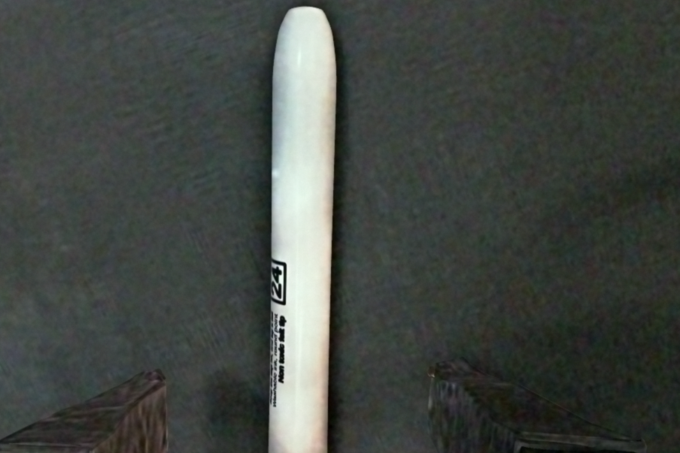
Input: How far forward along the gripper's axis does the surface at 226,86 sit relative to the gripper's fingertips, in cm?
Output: The surface at 226,86: 3.2 cm.
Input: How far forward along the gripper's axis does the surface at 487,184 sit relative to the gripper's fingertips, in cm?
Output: The surface at 487,184: 2.7 cm.
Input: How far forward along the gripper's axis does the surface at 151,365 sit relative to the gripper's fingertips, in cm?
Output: The surface at 151,365: 1.8 cm.
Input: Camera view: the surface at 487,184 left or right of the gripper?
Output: right
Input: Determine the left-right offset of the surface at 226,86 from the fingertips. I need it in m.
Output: 0.013 m to the left, more or less.
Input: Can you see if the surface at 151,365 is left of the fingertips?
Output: Yes
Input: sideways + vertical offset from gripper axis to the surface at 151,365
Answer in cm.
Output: The gripper should go 3.2 cm to the left and 1.1 cm down.
